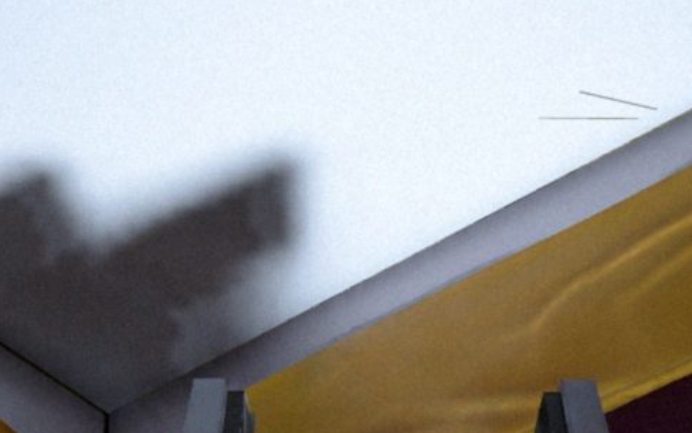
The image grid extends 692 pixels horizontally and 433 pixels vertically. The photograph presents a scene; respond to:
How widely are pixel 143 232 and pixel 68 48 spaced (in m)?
0.04

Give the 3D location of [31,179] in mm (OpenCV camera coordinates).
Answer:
(-54, -6, 174)

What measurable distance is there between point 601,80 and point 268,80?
56mm

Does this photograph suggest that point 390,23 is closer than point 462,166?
Yes

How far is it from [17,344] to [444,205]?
88mm

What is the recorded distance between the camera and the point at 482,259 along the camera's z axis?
0.19 m

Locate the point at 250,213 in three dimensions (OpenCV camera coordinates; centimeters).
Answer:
(-1.7, -0.1, 18.3)

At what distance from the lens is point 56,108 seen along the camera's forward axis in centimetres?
16.5

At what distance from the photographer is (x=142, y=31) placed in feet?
0.52

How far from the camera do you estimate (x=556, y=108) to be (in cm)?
17.4

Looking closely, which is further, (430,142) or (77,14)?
(430,142)

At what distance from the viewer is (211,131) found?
171mm

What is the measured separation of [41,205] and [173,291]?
0.101ft

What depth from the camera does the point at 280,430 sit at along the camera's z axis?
191 mm

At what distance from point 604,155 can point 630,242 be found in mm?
19

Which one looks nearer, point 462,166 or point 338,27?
point 338,27

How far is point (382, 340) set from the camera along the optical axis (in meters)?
0.19

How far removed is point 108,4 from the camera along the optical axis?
0.505 ft

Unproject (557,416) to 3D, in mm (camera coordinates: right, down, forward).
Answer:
(24, 23, 114)

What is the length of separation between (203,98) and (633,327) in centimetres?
7.9

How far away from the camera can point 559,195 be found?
0.18 metres
